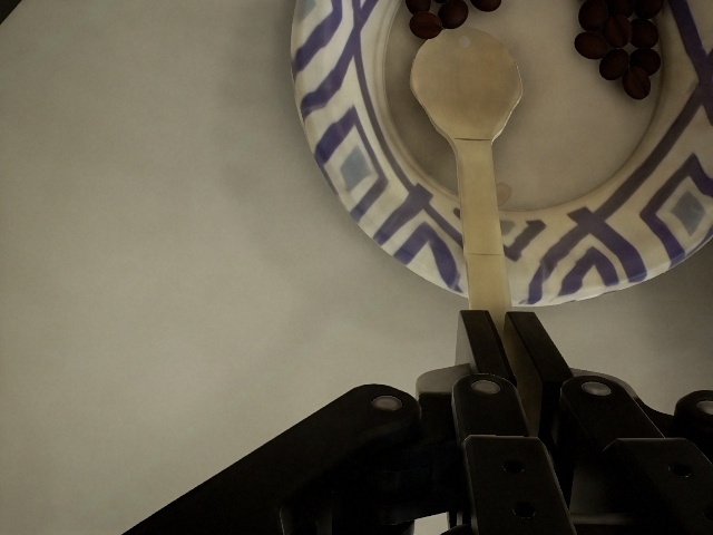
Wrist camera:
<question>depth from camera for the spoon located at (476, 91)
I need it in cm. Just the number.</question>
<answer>23.3</answer>
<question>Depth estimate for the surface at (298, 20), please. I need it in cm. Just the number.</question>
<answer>20.3</answer>
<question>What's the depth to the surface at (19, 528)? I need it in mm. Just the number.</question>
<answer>252</answer>
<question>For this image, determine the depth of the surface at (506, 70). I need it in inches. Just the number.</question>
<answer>9.1</answer>
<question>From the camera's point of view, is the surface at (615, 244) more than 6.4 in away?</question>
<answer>Yes.</answer>
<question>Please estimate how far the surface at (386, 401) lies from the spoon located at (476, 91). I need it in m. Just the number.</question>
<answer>0.146</answer>
